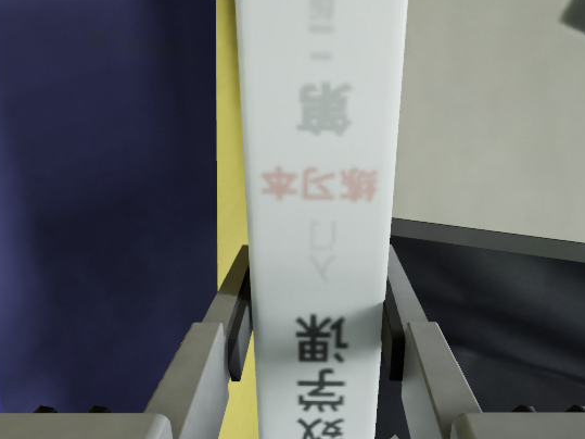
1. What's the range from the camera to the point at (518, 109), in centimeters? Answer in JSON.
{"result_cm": 27.4}
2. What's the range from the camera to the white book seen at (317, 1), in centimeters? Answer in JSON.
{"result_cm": 8.0}
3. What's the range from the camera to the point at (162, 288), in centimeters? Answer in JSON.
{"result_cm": 23.8}
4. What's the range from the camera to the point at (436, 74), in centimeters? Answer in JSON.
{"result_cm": 27.8}
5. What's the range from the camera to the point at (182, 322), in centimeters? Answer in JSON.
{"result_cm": 26.5}
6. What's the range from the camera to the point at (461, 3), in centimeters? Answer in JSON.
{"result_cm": 24.9}
